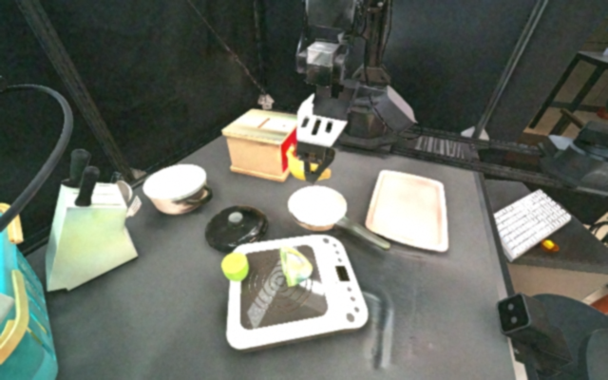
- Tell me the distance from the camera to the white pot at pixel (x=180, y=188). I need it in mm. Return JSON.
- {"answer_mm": 537}
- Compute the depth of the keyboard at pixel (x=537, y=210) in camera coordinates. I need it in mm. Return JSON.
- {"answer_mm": 839}
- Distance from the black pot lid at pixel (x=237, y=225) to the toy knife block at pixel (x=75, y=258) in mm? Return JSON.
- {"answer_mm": 225}
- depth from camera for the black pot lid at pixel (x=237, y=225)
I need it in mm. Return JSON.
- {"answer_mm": 427}
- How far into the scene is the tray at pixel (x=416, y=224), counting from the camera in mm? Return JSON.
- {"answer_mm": 462}
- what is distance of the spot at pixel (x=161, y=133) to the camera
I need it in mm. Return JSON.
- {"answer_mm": 591}
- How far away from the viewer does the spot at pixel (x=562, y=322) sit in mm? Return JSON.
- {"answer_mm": 604}
